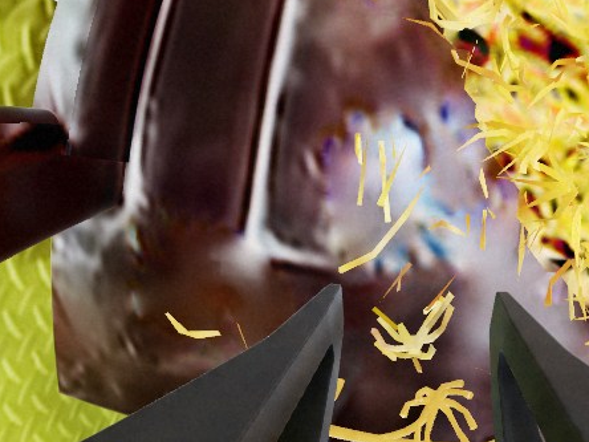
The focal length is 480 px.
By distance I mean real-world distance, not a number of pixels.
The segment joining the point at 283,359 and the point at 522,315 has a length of 5 centimetres.
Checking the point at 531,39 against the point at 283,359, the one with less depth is the point at 283,359.
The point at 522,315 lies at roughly 9 centimetres from the camera.
